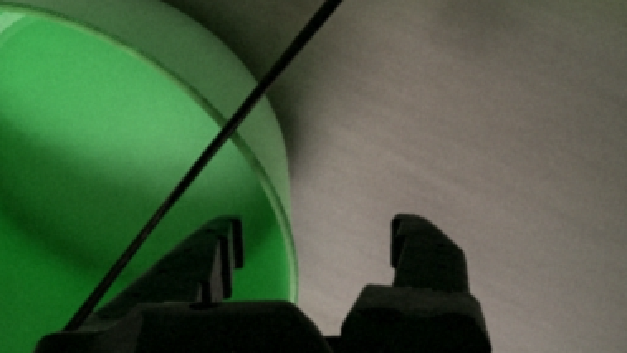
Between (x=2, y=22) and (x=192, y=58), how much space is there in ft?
0.204

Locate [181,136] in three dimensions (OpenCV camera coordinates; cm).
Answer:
(-3.3, -1.0, 24.5)

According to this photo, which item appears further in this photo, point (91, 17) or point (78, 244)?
point (78, 244)

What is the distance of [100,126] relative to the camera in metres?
0.250

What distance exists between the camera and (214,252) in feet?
0.620

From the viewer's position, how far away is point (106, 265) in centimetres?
27.6

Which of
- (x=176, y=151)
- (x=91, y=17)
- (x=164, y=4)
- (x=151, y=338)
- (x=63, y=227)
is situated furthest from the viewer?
(x=63, y=227)

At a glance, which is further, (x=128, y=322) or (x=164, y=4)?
(x=164, y=4)

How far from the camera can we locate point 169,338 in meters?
0.132

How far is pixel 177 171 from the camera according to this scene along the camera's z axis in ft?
0.826

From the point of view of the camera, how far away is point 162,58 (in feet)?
0.633

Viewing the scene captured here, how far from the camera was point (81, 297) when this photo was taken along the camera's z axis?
27.2 centimetres

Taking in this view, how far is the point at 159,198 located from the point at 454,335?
141mm

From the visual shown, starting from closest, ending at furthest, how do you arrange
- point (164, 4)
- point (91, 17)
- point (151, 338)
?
point (151, 338) < point (91, 17) < point (164, 4)

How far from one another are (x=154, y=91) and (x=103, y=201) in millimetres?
40

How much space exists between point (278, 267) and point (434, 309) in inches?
3.81

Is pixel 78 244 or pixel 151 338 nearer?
pixel 151 338

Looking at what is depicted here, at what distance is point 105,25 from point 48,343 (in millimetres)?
71

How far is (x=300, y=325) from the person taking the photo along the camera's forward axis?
0.441 ft

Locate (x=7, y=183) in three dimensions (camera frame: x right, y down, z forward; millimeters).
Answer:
(-83, 2, 269)

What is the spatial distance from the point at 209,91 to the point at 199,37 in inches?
0.97

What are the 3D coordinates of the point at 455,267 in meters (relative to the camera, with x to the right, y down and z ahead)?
(0.026, 0.017, 0.182)

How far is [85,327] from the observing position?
157 millimetres
